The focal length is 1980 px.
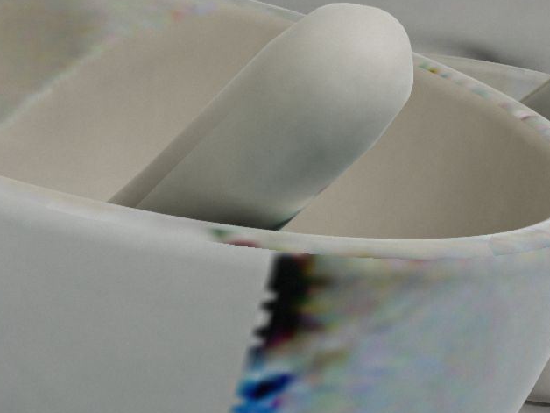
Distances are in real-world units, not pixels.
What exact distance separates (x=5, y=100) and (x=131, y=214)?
5.98 inches

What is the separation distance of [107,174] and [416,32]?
15.8 cm

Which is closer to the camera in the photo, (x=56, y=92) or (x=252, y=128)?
(x=252, y=128)

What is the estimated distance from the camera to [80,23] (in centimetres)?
42.4

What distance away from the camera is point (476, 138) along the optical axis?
0.398 meters

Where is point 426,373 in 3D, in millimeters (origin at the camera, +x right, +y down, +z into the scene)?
(23, 25, 300)

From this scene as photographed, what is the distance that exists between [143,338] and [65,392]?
0.015 metres

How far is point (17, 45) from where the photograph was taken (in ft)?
1.378

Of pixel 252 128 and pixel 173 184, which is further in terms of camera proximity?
pixel 173 184

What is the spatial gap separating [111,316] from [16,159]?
15.0 centimetres

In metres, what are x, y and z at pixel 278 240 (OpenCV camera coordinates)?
(0.001, 0.005, 0.279)

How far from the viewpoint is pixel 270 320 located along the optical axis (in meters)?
0.282

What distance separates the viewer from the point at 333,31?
258 millimetres

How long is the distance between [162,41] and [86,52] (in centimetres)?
1.7

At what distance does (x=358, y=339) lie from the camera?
28.9cm

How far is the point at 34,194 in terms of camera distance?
0.275 m

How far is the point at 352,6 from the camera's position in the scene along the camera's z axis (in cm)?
26.1

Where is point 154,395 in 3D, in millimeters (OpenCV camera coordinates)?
(-17, 27, 284)

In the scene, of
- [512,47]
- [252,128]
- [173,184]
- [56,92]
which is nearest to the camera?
[252,128]

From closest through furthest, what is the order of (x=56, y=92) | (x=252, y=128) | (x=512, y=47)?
(x=252, y=128) < (x=56, y=92) < (x=512, y=47)

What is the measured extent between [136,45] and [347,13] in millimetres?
174

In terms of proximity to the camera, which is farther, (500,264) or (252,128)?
(500,264)

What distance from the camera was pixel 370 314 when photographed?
28.7 centimetres
